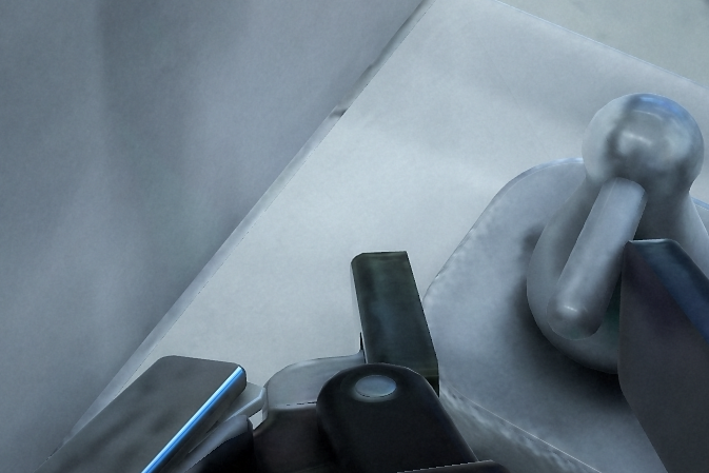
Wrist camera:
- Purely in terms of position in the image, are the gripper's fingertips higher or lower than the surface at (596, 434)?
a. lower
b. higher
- b.
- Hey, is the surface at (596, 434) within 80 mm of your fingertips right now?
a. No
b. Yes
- b.
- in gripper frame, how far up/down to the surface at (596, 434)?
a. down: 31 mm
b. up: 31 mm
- a.
